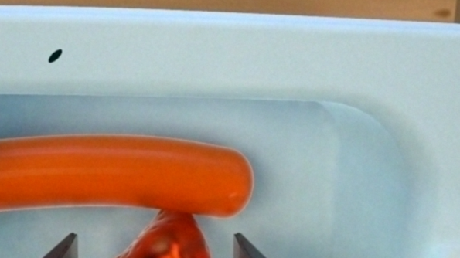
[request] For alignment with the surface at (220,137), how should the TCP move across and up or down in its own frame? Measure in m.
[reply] 0.027 m to the right, 0.039 m up
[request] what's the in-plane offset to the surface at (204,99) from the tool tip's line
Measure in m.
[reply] 0.020 m to the right, 0.055 m up
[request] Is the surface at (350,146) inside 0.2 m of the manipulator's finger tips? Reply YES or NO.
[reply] YES
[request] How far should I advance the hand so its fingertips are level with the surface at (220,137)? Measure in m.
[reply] 0.021 m
